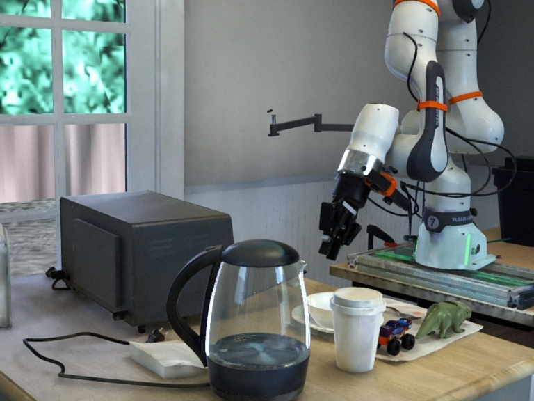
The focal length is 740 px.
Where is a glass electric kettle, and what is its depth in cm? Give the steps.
Location: (245, 360)
Opposite edges: (234, 243), (242, 396)
Apparent size = √((242 − 234)² + (396 − 243)²) = 153 px
Real size ≈ 21.4 cm
Depth = focal length × real size ÷ apparent size = 740 × 21.4 ÷ 153 = 103.5 cm
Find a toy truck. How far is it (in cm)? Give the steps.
Location: (391, 330)
Opposite edges: (391, 320), (397, 354)
Apparent size = √((397 − 391)² + (354 − 320)²) = 35 px
Real size ≈ 5.9 cm
Depth = focal length × real size ÷ apparent size = 740 × 5.9 ÷ 35 = 124.7 cm
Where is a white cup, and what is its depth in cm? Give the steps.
Location: (350, 344)
Opposite edges: (334, 340), (377, 343)
Apparent size = √((377 − 334)² + (343 − 340)²) = 43 px
Real size ≈ 6.8 cm
Depth = focal length × real size ÷ apparent size = 740 × 6.8 ÷ 43 = 117.0 cm
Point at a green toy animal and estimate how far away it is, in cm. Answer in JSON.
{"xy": [456, 313], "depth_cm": 135.3}
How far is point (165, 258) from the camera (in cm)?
132.5
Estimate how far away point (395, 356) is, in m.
1.24
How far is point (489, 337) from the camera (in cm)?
135.3
